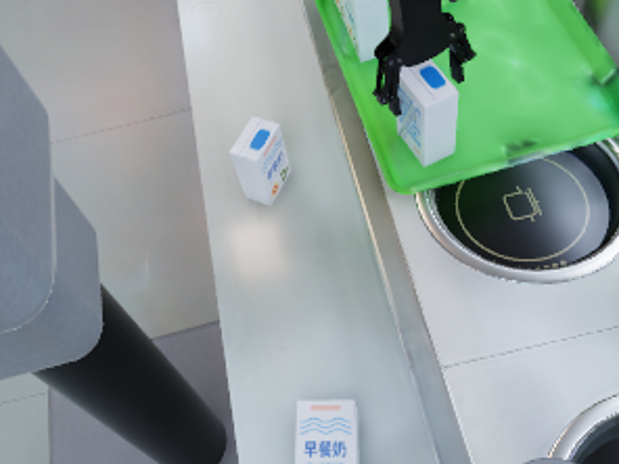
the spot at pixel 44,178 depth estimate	604 mm
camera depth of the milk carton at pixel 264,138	848 mm
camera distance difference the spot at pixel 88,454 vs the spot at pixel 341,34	428 mm
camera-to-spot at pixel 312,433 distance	725 mm
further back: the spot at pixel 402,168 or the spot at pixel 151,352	The spot at pixel 151,352
